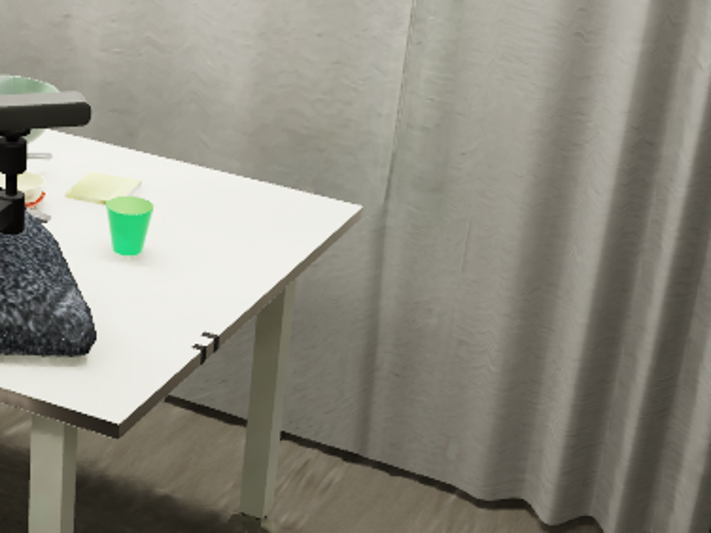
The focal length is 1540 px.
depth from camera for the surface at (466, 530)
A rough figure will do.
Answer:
3.2 meters
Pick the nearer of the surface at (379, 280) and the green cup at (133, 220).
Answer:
the green cup at (133, 220)
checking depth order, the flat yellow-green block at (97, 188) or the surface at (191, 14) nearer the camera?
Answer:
the flat yellow-green block at (97, 188)
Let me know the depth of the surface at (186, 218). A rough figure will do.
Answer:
2.7 meters
